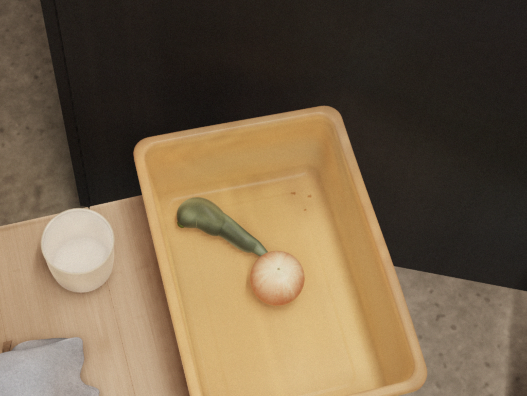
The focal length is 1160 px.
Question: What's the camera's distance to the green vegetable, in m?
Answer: Approximately 1.57m.

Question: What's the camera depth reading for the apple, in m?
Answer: Approximately 1.51m.

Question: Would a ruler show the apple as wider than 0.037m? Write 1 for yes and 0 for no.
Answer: 1

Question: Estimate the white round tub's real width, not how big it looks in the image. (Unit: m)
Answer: Approximately 0.09m.

